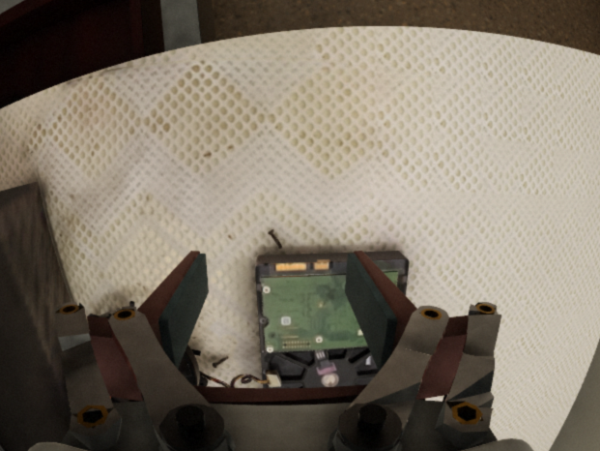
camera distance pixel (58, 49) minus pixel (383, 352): 13.6 cm
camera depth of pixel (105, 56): 24.0 cm
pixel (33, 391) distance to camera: 15.2 cm
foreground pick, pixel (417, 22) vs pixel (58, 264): pixel (58, 264)
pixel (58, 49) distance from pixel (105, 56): 5.9 cm
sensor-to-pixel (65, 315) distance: 7.3 cm
